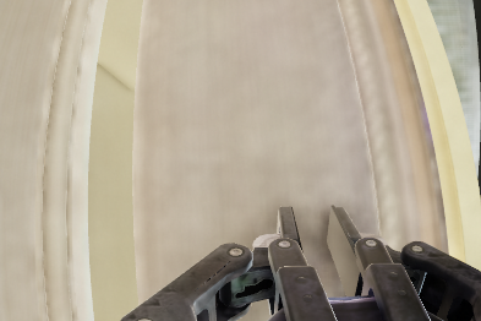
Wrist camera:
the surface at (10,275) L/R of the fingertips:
Left.
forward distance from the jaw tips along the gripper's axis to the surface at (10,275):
1.8 cm.
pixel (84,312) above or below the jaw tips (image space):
Below.
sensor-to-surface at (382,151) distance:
19.5 cm.
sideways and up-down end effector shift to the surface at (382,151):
Right 4.9 cm, then up 3.0 cm.
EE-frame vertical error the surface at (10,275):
Down 6.1 cm.
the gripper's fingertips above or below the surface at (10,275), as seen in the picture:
Above.
